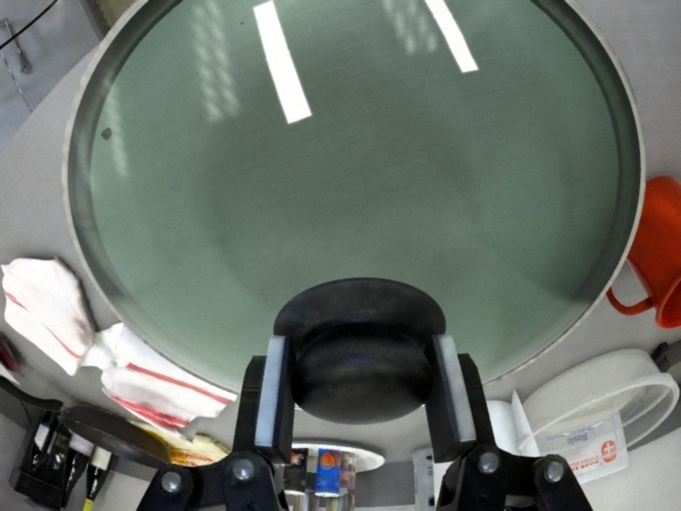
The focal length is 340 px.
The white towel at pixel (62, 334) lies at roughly 29.4 centimetres from the camera.
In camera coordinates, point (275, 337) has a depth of 10.0 centimetres.
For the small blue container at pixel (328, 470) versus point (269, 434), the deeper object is the small blue container at pixel (328, 470).
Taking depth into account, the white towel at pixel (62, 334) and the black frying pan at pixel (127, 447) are 66.0 centimetres apart.
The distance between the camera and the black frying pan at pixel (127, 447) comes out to 70.6 centimetres.
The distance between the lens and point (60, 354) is 37.1 centimetres.
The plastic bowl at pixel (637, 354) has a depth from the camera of 30.4 centimetres.
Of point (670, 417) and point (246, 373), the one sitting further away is point (670, 417).
